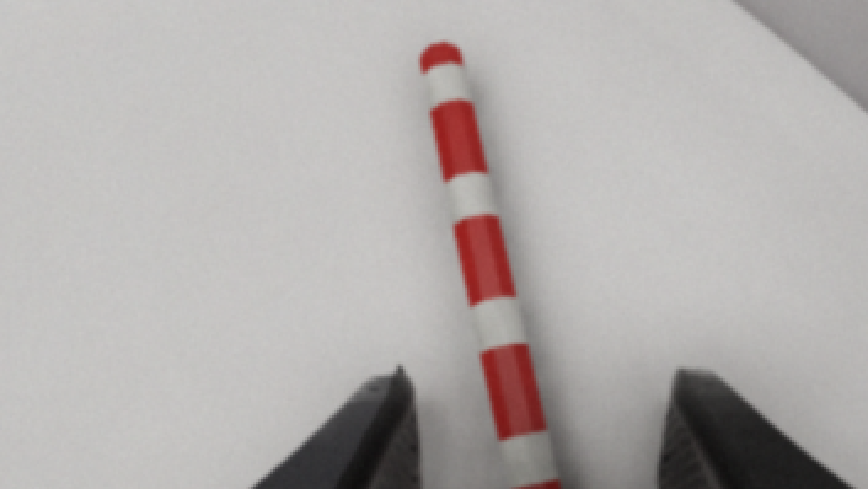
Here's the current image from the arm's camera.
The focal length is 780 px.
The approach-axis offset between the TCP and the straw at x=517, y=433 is 6 millimetres.
